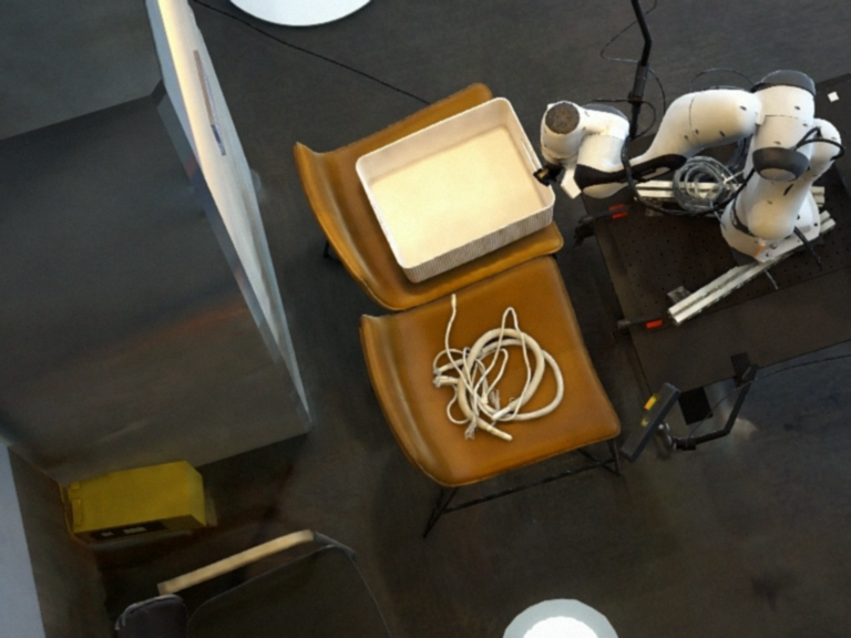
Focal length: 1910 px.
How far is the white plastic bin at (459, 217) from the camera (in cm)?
449.4
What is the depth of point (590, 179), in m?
3.84
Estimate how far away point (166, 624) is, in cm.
424.0
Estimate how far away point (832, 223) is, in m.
4.33
